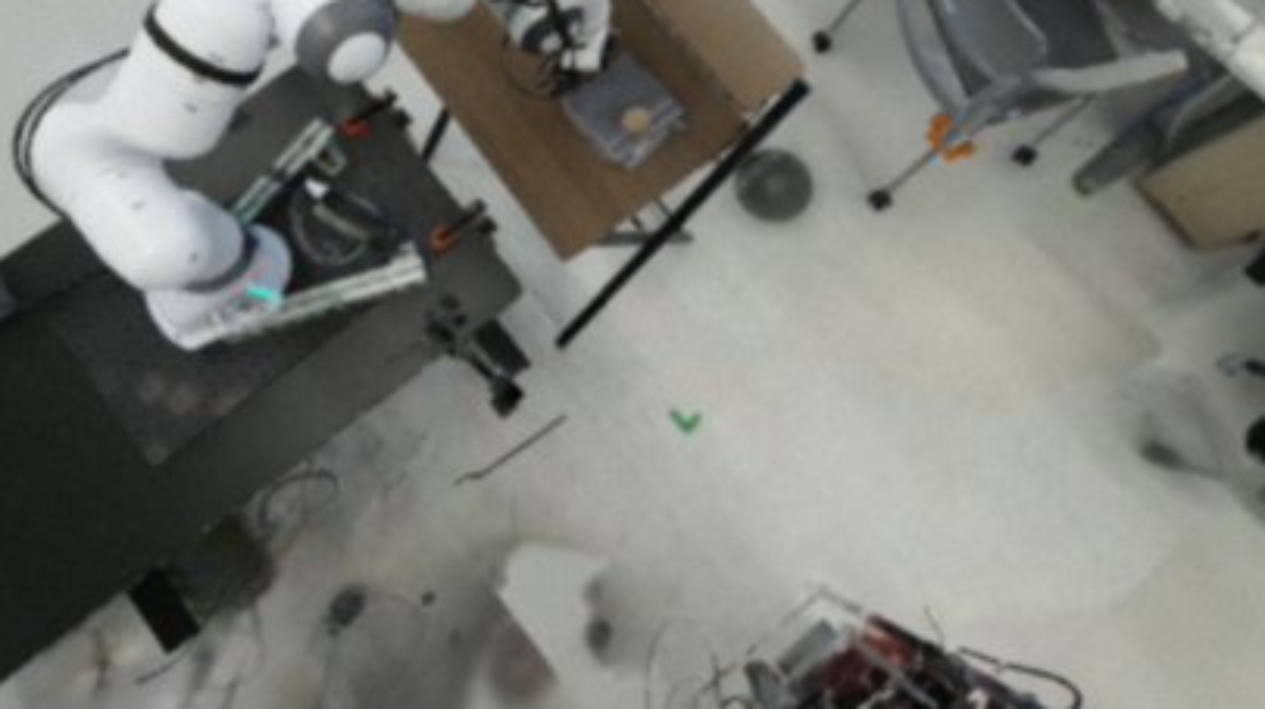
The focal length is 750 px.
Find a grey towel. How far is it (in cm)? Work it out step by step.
Position in the image: (604, 110)
Edges: (587, 140), (661, 84)
Apparent size = sqrt((661 - 587)^2 + (140 - 84)^2) = 93 px
Physical size ≈ 17.6 cm
Depth = focal length * physical size / apparent size = 750 * 17.6 / 93 = 141.9 cm
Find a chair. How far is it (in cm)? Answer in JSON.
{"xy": [1016, 57], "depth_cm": 148.6}
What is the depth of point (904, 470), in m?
2.01
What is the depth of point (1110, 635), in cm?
194.3
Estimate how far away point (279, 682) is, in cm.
183.0
